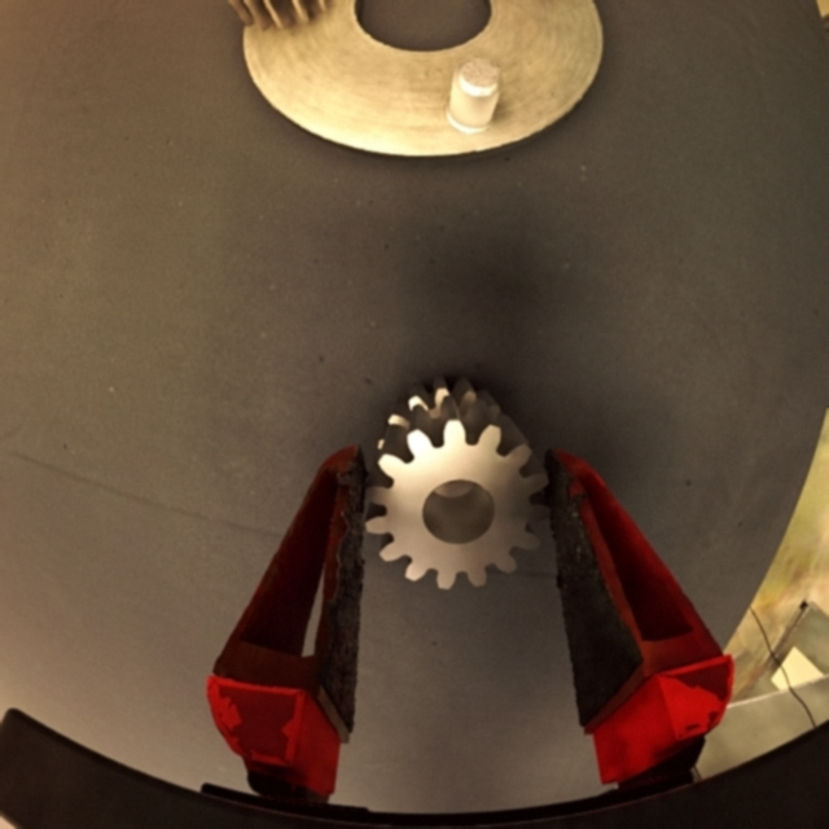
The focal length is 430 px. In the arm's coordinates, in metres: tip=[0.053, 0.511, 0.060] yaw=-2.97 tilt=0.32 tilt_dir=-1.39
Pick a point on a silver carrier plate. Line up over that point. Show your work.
Silver carrier plate: pixel (443, 96)
Where the gripper would land: (446, 424)
Gap right in the picture ≈ -0.002 m
Gap up in the picture ≈ 0.114 m
Picture right, in the arm's axes = (cos(yaw), sin(yaw)) = (cos(-2.97), sin(-2.97)) = (-0.985, -0.171)
Picture up, in the arm's axes = (-sin(yaw), cos(yaw)) = (0.171, -0.985)
Move = gap right × picture right + gap up × picture up = -0.002 × (-0.985, -0.171) + 0.114 × (0.171, -0.985) = (0.021, -0.112) m
Target = tip + move = (0.053, 0.511) + (0.021, -0.112) = (0.074, 0.399) m
Distance to move = √(0.021² + (-0.112)²) = 0.114 m
Lined up already (within 0.02 m)? 0.114 ≥ 0.02, so no
